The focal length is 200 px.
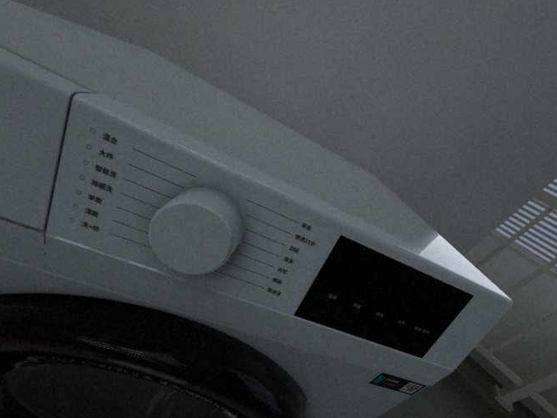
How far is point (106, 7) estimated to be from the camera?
575mm

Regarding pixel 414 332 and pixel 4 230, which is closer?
pixel 4 230

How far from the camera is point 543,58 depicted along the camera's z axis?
532 millimetres

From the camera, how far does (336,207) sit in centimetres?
17.5

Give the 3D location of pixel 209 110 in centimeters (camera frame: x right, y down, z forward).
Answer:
(-8.0, -11.7, 26.0)

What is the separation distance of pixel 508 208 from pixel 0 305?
1.243m

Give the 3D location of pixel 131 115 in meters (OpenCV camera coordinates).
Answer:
(-0.092, -0.059, 0.142)

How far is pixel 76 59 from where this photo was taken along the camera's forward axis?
0.188 metres

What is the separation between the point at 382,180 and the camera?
28.27 inches

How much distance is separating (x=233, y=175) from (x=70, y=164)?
0.328 feet

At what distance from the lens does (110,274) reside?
0.165 metres

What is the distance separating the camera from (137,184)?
0.477 feet

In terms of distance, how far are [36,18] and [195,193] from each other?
286 millimetres

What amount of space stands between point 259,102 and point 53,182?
0.586 m

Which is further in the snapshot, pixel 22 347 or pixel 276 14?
pixel 276 14

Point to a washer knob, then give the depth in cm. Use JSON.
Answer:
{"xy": [205, 240], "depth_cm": 12.5}

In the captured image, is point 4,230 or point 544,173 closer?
point 4,230

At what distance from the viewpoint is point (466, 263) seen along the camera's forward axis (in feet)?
0.720
